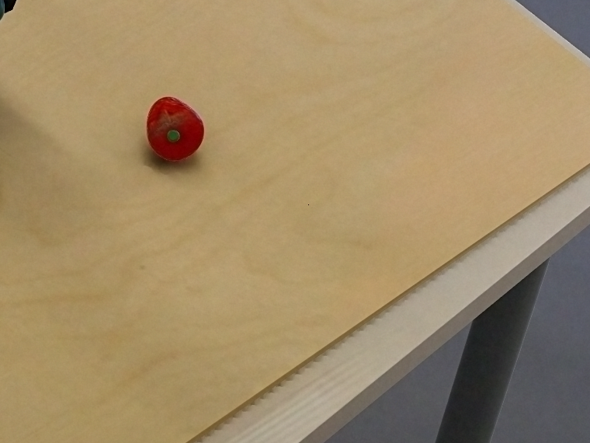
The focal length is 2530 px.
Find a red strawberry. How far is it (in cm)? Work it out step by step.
Location: (177, 142)
Edge pixels: (150, 107), (194, 151)
Size in pixels = √((194 - 150)² + (151 - 107)²) = 62 px
True size ≈ 4.4 cm
Depth = focal length × true size / size in pixels = 2530 × 4.4 / 62 = 179.5 cm
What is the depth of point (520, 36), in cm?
197.3
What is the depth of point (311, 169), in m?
1.80
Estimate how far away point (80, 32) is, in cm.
187.6
